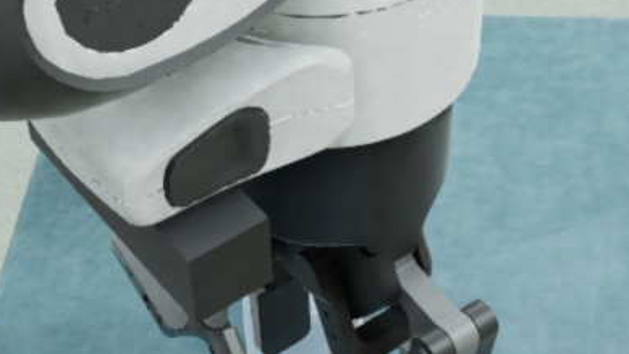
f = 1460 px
**Question:** depth check: the point at [178, 231] beyond the point at [523, 295]?
**Answer:** no

**Question:** Find the distance between the point at [240, 296] and the camera.
**Answer:** 15.3 inches

**Question:** Looking at this photo, is the point at [304, 298] farther from the camera than the point at [610, 345]?
**Answer:** no

**Question:** Distance of the point at [460, 288] from the lens?
**Answer:** 35.2 inches

**Question:** How distant is the point at [610, 345] from the point at [223, 143]?
**Answer:** 21.1 inches

**Question:** Please estimate how far the point at [304, 298] lies from the point at [523, 295].
**Answer:** 14.3 inches

